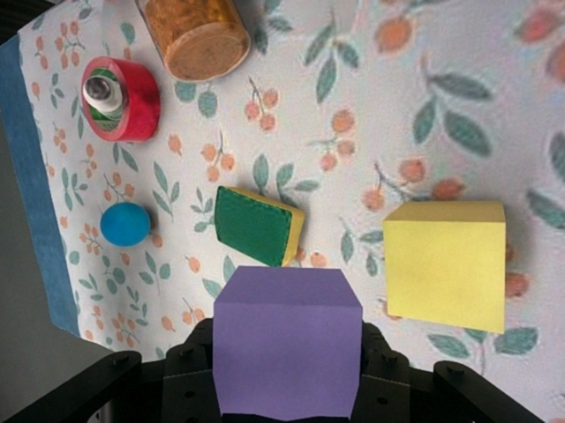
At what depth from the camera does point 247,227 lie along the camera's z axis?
0.339 meters

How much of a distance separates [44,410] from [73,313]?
0.736 metres

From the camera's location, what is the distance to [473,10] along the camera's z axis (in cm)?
22.4

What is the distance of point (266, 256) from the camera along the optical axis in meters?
0.334

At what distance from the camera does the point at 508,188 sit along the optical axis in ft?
0.769

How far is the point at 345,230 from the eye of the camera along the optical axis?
313 millimetres

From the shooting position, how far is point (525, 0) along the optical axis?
208 mm

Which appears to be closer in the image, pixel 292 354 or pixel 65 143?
pixel 292 354

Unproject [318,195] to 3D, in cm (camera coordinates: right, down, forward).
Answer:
(3.6, -1.6, 31.9)

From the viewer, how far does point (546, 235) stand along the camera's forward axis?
0.228 m

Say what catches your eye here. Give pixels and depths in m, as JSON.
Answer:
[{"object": "blue ball", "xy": [131, 218], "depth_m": 0.435}, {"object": "yellow cube", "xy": [448, 256], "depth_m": 0.201}]

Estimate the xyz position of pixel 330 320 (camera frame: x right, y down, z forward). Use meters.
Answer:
(0.016, 0.036, 0.108)

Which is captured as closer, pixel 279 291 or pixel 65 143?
pixel 279 291

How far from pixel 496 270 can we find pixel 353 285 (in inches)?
5.88

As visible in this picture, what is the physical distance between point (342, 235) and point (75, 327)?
26.17 inches

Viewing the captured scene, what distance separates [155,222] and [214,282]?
0.421 feet

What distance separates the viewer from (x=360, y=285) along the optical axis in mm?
316

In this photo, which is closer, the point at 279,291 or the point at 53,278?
the point at 279,291
